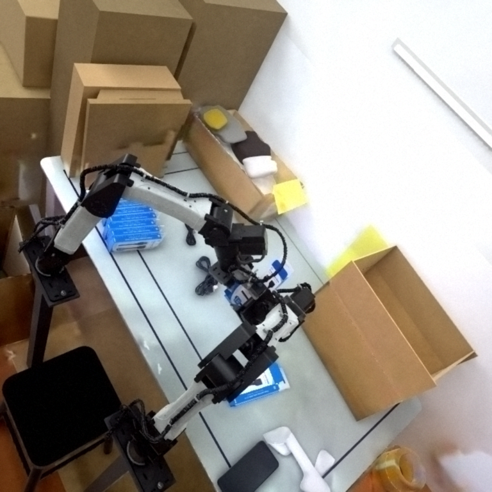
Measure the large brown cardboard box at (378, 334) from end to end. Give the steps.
True size ≈ 39.3 cm
Opposite edges: (334, 274), (421, 393)
Apparent size = sqrt((421 - 334)^2 + (393 - 274)^2) = 147 px
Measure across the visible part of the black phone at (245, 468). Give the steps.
True size ≈ 8.2 cm
Opposite edges: (237, 460), (260, 485)
Apparent size = sqrt((260 - 237)^2 + (485 - 460)^2) = 34 px
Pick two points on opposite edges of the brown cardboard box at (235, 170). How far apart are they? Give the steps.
True size ≈ 26.3 cm
Opposite edges: (214, 189), (267, 144)
Apparent size = sqrt((267 - 214)^2 + (189 - 144)^2) = 70 px
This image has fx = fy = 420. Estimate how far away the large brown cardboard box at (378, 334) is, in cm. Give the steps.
Distance = focal length * true size / apparent size = 420 * 39.3 / 147 = 112.3 cm
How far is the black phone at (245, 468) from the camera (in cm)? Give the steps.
Distance = focal length * true size / apparent size = 420 * 8.2 / 34 = 101.3 cm
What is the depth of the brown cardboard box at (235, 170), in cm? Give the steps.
Distance = focal length * true size / apparent size = 420 * 26.3 / 70 = 157.8 cm
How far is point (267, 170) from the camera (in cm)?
150.2
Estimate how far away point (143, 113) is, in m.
1.212
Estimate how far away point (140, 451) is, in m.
0.924
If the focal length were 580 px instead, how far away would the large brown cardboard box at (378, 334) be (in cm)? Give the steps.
Distance = focal length * true size / apparent size = 580 * 39.3 / 147 = 155.1 cm
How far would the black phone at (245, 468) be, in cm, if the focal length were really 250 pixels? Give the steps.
Distance = focal length * true size / apparent size = 250 * 8.2 / 34 = 60.3 cm
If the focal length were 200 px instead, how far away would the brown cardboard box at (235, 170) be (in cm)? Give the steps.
Distance = focal length * true size / apparent size = 200 * 26.3 / 70 = 75.1 cm
